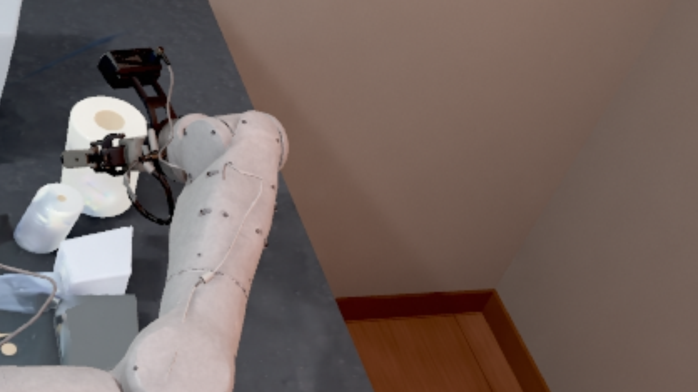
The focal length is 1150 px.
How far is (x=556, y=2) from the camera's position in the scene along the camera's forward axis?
93.32 inches

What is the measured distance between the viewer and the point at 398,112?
2449mm

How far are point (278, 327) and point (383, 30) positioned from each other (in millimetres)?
907

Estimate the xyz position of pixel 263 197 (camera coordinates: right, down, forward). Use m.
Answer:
(-0.088, 0.002, 1.177)

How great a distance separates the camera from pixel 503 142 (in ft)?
8.674

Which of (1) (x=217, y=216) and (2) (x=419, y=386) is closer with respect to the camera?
(1) (x=217, y=216)

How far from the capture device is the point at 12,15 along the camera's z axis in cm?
144.8

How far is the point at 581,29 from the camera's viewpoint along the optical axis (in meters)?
2.455

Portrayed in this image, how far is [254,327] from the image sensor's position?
150.8cm

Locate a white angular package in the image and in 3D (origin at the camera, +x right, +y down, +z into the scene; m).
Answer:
(85, 256), at (-0.327, 0.075, 1.434)

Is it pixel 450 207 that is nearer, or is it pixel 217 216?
pixel 217 216

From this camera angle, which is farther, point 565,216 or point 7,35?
point 565,216

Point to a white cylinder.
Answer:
(62,199)

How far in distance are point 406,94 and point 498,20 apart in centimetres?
24.1

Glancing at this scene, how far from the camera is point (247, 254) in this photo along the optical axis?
1.139 m

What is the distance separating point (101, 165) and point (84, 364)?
0.235 meters

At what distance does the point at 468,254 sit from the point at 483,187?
249mm

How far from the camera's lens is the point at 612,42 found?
2.519m

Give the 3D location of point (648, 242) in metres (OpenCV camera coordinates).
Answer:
(0.663, 0.104, 2.558)
